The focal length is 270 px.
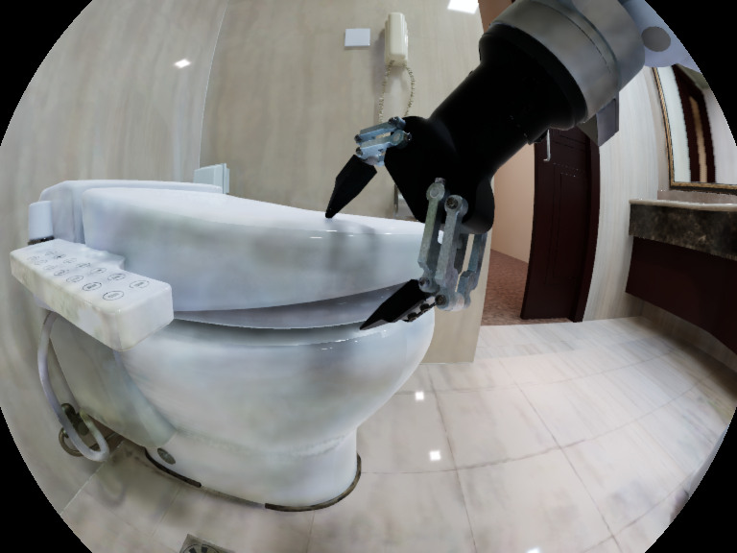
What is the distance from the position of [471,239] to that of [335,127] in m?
0.574

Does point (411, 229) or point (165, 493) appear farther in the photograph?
point (165, 493)

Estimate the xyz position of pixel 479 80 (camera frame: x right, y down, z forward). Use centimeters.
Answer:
(5.4, -9.5, 9.9)

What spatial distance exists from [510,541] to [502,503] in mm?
99

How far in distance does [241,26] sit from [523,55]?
1208 millimetres

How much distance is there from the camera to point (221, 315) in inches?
8.69

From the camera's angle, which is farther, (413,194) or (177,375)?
(177,375)

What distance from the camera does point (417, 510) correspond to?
0.386 metres

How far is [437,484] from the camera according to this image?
44.8cm

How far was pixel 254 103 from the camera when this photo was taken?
2.439 ft

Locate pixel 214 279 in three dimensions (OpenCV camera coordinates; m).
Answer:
(-0.122, 0.003, 0.190)

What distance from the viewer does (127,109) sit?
0.404m

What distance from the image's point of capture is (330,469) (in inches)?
15.00

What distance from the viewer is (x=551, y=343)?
41.11 inches

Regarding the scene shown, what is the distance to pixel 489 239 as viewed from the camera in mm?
835

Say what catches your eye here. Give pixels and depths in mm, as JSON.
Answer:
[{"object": "toilet lid", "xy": [193, 235], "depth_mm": 181}]

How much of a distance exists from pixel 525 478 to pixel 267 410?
1.952 feet

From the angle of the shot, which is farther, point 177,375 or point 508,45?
point 177,375
